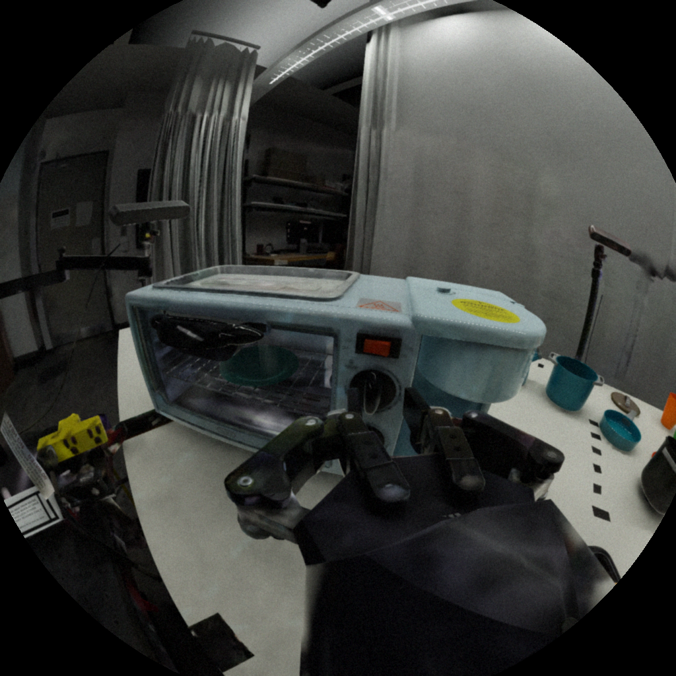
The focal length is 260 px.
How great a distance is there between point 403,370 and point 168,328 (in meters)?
0.19

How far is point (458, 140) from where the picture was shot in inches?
31.35

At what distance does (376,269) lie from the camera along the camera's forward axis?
1287 mm

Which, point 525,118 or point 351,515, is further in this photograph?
point 525,118

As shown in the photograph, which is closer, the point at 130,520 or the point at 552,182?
the point at 130,520

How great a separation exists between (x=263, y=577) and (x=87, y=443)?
10.11 inches

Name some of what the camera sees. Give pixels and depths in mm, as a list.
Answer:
- small teal saucepan (610, 428): 263 mm
- teal pot (573, 385): 346 mm

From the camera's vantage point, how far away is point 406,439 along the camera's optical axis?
27.7 centimetres

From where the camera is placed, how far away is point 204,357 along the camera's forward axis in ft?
0.67

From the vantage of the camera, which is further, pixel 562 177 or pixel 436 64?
pixel 436 64

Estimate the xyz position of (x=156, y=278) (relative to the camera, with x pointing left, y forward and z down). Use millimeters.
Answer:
(1316, 1496, -432)

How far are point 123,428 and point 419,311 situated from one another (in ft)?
1.27

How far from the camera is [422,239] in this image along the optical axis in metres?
1.09

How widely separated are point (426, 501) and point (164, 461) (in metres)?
0.33

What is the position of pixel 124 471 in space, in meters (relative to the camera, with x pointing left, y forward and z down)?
(1.089, 0.856, 0.682)

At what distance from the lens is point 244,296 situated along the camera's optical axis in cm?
20.8

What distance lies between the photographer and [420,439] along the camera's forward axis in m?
0.13

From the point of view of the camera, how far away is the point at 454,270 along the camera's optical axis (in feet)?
3.34
